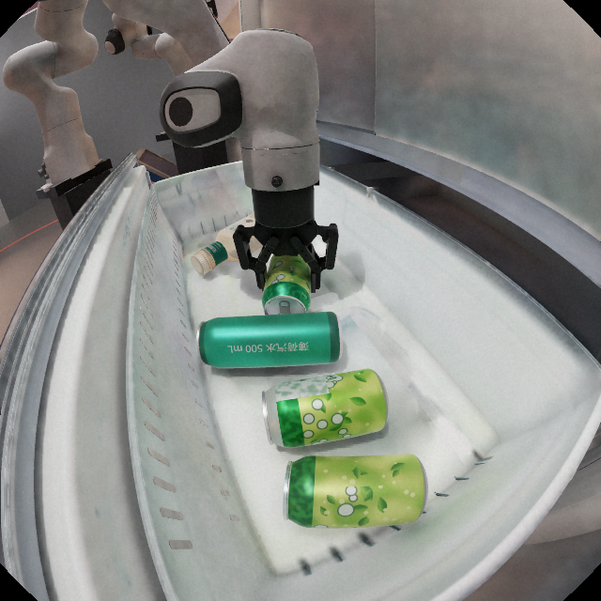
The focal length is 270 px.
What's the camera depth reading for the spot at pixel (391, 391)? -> 29.9 cm
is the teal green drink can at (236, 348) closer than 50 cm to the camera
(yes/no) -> yes
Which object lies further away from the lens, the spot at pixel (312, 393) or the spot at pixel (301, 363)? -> the spot at pixel (301, 363)
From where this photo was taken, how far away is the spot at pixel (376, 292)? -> 41.5 cm
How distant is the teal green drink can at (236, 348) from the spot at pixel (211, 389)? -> 6.8 cm
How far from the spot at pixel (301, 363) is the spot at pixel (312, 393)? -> 7.6 cm
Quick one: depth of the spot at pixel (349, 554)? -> 16.1 cm
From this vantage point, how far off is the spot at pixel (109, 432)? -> 11.1 cm
